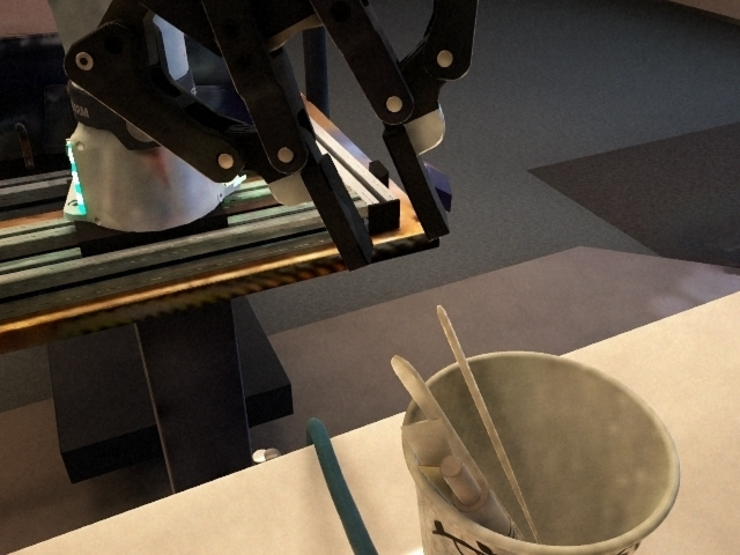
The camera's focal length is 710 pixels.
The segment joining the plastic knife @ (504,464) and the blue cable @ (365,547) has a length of 0.060 m.
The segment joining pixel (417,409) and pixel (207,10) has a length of 0.143 m.
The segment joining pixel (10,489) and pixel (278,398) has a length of 0.567 m.
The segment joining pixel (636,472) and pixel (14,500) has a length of 1.470 m.
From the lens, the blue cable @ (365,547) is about 0.262 m away.
